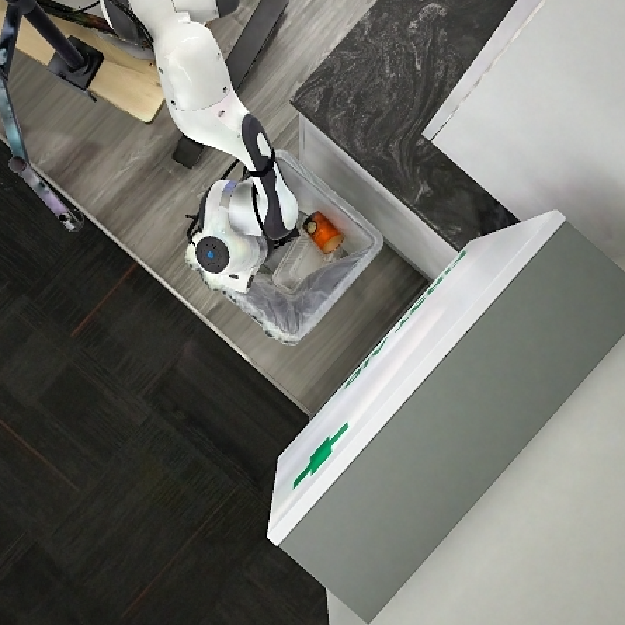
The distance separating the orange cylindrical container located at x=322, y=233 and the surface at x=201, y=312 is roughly 0.65 m.
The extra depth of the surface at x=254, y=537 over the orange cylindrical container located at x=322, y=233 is 0.46 m.
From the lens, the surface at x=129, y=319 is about 2.50 m away.
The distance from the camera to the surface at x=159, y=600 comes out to 2.52 m.
